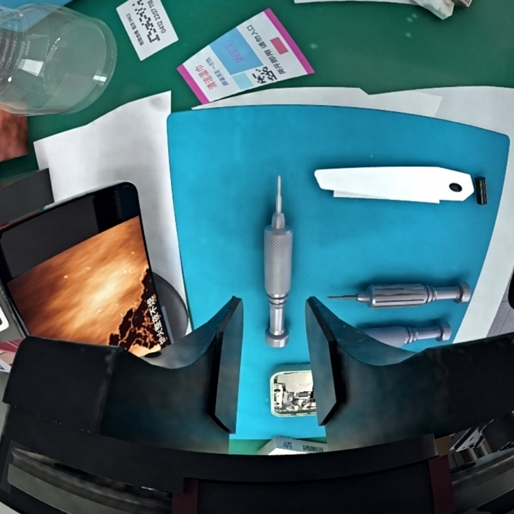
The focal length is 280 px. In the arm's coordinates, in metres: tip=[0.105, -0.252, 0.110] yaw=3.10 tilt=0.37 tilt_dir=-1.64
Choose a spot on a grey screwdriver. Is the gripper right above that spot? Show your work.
Grey screwdriver: at (273, 263)
Spot straight below the gripper: (271, 271)
Offset right in the picture ≈ 0.001 m
Offset up in the picture ≈ 0.006 m
Picture right, in the arm's axes = (cos(yaw), sin(yaw)) = (cos(3.10), sin(3.10)) = (-0.999, 0.042)
Picture up, in the arm's axes = (-sin(yaw), cos(yaw)) = (-0.042, -0.999)
Move = offset right * picture right + offset up * picture up = 0.001 * (-0.999, 0.042) + 0.006 * (-0.042, -0.999) = (-0.001, -0.006) m
Target = tip + move = (0.105, -0.252) + (-0.001, -0.006) = (0.104, -0.258) m
Length of the move = sqrt((-0.001)^2 + (-0.006)^2) = 0.006 m
Lined up (within 0.02 m)? 0.006 < 0.02, so yes
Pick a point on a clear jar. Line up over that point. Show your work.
Clear jar: at (71, 52)
Spot straight below the gripper: (271, 271)
Offset right in the picture ≈ -0.089 m
Offset up in the picture ≈ 0.126 m
Picture right, in the arm's axes = (cos(yaw), sin(yaw)) = (cos(3.10), sin(3.10)) = (-0.999, 0.042)
Picture up, in the arm's axes = (-sin(yaw), cos(yaw)) = (-0.042, -0.999)
Move = offset right * picture right + offset up * picture up = -0.089 * (-0.999, 0.042) + 0.126 * (-0.042, -0.999) = (0.084, -0.130) m
Target = tip + move = (0.105, -0.252) + (0.084, -0.130) = (0.189, -0.382) m
Length of the move = sqrt(0.084^2 + (-0.130)^2) = 0.155 m
Lined up already (within 0.02 m)? 0.155 >= 0.02, so no
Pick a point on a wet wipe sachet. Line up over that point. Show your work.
Wet wipe sachet: at (226, 75)
Spot straight below the gripper: (271, 271)
Offset right in the picture ≈ -0.024 m
Offset up in the picture ≈ 0.109 m
Picture right, in the arm's axes = (cos(yaw), sin(yaw)) = (cos(3.10), sin(3.10)) = (-0.999, 0.042)
Picture up, in the arm's axes = (-sin(yaw), cos(yaw)) = (-0.042, -0.999)
Move = offset right * picture right + offset up * picture up = -0.024 * (-0.999, 0.042) + 0.109 * (-0.042, -0.999) = (0.019, -0.110) m
Target = tip + move = (0.105, -0.252) + (0.019, -0.110) = (0.124, -0.362) m
Length of the move = sqrt(0.019^2 + (-0.110)^2) = 0.112 m
Lined up already (within 0.02 m)? 0.112 >= 0.02, so no
